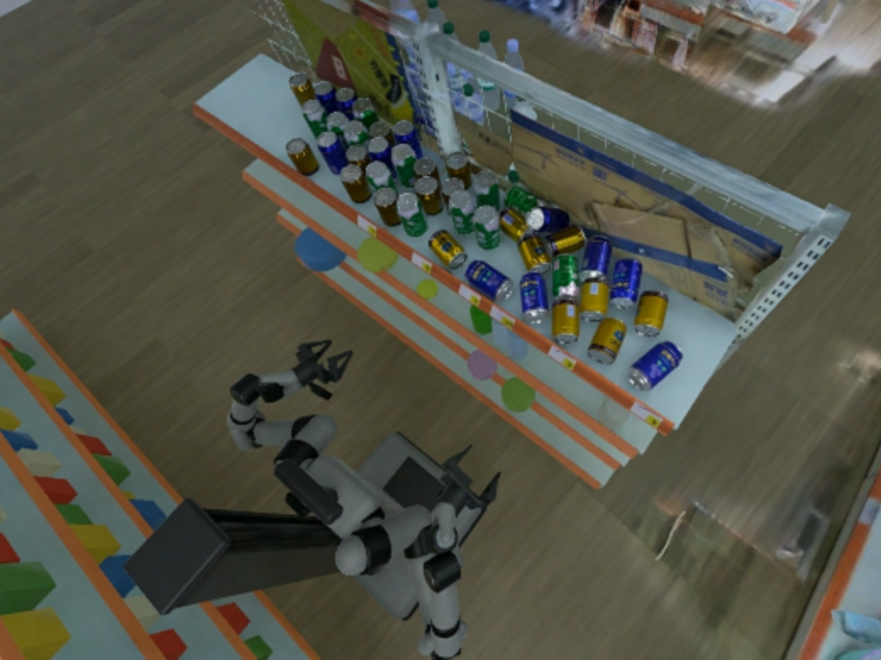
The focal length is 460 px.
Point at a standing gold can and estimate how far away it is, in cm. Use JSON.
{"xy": [297, 149], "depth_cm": 129.9}
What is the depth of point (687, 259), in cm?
101.3
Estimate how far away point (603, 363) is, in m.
1.056
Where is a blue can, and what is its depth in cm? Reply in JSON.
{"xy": [487, 285], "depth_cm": 110.6}
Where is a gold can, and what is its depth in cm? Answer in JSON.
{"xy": [441, 237], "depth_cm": 116.4}
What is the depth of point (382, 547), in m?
1.045
